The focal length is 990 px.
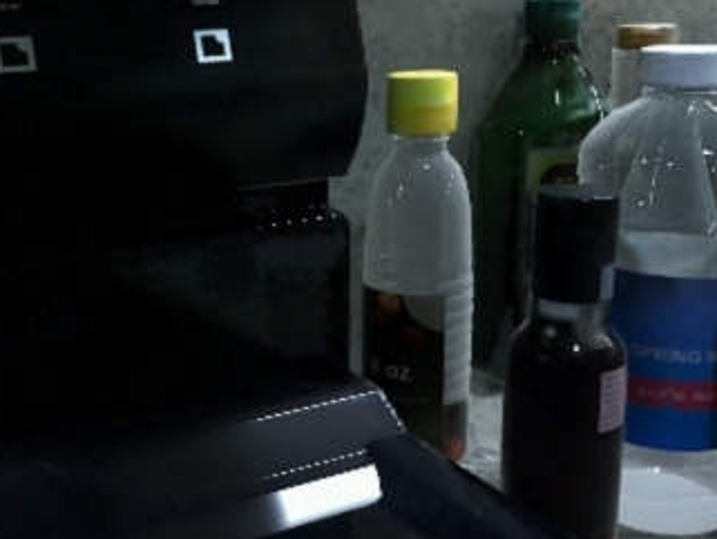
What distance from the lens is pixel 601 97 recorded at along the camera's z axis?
23.56 inches

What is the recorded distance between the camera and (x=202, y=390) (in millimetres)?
418

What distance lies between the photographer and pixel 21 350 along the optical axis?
1.211 ft

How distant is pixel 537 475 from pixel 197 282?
161mm

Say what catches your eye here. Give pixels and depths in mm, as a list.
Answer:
- sauce bottle (425,247): 483 mm
- small dark bottle (550,437): 415 mm

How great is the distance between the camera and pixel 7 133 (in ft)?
1.095

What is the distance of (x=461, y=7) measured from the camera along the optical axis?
0.585m

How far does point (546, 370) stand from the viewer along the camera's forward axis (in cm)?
41.0

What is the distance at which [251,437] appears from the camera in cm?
39.7

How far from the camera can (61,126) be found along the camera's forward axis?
0.344 metres

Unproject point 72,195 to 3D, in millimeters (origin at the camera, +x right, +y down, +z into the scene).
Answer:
(-107, -28, 364)

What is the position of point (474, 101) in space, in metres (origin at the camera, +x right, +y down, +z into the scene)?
(0.068, -0.100, 0.607)
